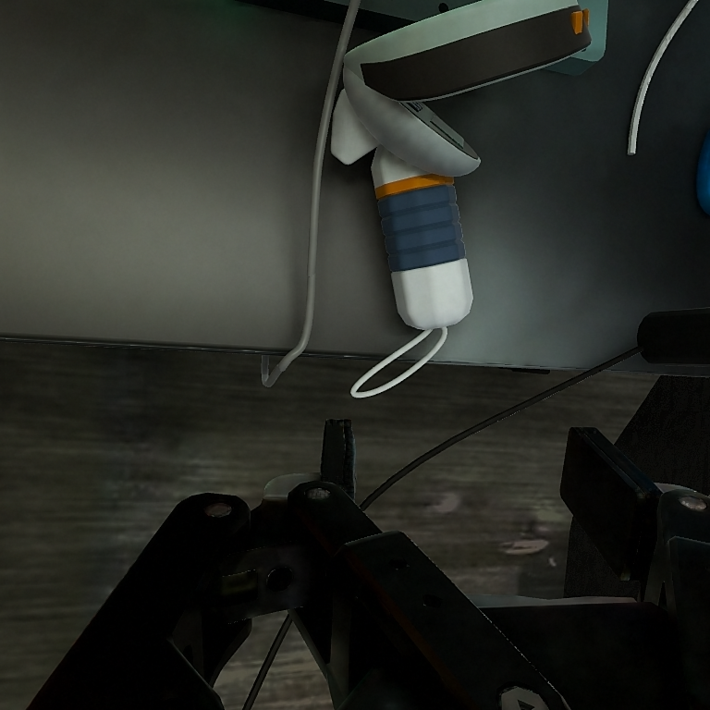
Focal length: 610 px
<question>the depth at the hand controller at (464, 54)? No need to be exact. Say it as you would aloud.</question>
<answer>eight inches</answer>
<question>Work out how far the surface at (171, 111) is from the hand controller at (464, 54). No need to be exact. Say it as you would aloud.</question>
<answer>five inches</answer>
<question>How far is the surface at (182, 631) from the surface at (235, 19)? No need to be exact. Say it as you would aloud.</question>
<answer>ten inches</answer>
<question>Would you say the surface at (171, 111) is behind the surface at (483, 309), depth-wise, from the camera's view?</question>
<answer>no</answer>
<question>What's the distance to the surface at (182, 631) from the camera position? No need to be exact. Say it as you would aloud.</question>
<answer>three inches</answer>
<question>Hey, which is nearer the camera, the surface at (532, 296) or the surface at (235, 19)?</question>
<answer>the surface at (235, 19)</answer>
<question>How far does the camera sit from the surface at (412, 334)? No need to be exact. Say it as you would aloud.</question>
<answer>eleven inches</answer>
